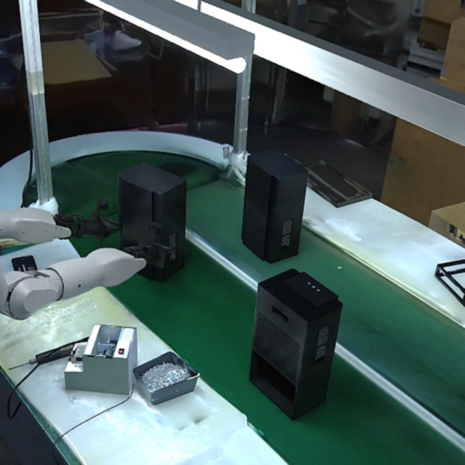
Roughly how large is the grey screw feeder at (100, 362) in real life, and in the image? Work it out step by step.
Physical size: about 18.4 cm
Edge pixels: (98, 392), (104, 324)
Size in the image = sqrt((104 - 98)^2 + (392 - 324)^2) = 68 px
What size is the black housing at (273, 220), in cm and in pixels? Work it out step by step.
Physical size: about 40.9 cm
Edge pixels: (270, 263), (278, 150)
Size in the image = sqrt((278 - 270)^2 + (263 - 150)^2) = 113 px
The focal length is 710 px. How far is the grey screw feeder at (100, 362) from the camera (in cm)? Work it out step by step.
Depth = focal length * physical size / size in the image = 710 * 18.4 / 68 = 192.1 cm
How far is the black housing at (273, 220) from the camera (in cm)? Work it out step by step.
Depth = focal length * physical size / size in the image = 710 * 40.9 / 113 = 257.0 cm
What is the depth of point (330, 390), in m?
2.07
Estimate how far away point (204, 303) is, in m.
2.38
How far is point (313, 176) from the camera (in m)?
3.13
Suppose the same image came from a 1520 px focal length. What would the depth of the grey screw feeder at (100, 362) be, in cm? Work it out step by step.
Depth = focal length * physical size / size in the image = 1520 * 18.4 / 68 = 411.3 cm
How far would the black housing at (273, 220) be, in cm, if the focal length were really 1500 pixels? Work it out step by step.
Depth = focal length * physical size / size in the image = 1500 * 40.9 / 113 = 542.9 cm
